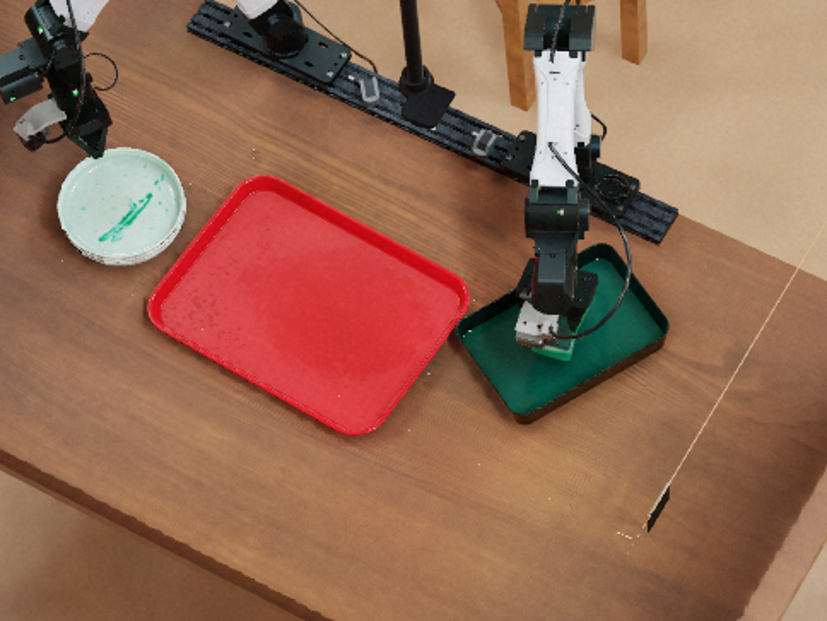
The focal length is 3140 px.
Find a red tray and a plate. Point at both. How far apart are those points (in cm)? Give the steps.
Red tray: pixel (363, 334), depth ≈ 452.5 cm
Plate: pixel (93, 201), depth ≈ 462.3 cm
Difference across the image ≈ 44.9 cm
Depth difference = 462.3 - 452.5 = 9.8 cm
Total distance = √(difference across the image² + depth difference²) = √(44.9² + 9.8²) = 46.0 cm
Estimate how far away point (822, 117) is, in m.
5.549
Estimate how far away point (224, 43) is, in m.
4.749
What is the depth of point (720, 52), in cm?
562.4
